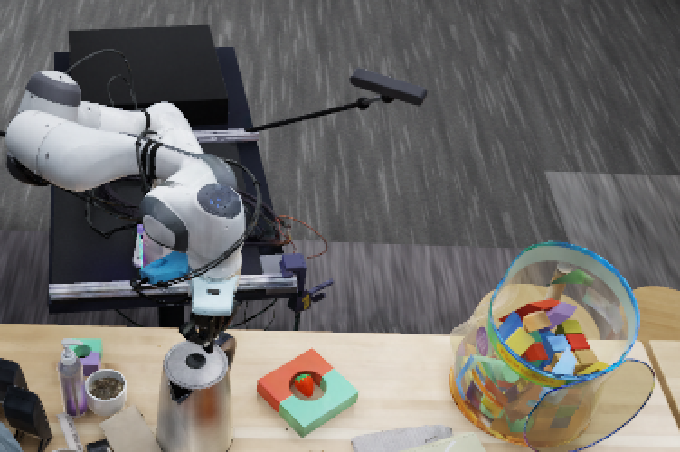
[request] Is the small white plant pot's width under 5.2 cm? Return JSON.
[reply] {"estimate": false}
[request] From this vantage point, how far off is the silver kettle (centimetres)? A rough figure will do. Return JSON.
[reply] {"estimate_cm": 169}
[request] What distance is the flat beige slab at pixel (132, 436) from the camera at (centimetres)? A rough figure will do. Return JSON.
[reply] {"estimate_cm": 179}
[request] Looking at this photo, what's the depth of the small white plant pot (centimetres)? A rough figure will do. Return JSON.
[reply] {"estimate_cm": 185}
